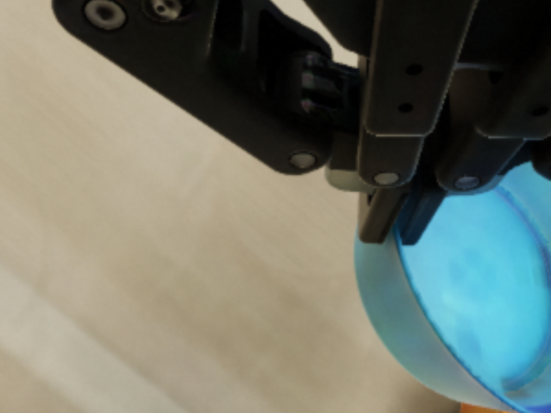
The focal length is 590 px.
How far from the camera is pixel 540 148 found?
0.12m

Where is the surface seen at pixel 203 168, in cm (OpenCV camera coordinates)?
(-3.6, -1.7, 30.0)

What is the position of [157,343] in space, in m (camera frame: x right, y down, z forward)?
(-0.053, 0.062, 0.257)

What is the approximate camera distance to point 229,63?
9.9 cm

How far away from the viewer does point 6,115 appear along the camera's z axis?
0.28 metres

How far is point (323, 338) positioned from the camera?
283 millimetres

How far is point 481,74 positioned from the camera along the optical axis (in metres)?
0.10

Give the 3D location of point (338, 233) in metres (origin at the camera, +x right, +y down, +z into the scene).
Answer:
(0.033, 0.015, 0.309)

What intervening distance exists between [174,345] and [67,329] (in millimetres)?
46

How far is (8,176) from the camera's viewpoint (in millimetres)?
267

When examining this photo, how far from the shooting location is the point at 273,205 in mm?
304

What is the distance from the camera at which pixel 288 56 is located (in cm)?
12.3

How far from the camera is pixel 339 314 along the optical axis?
0.954ft

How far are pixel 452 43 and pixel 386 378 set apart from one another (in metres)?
0.23
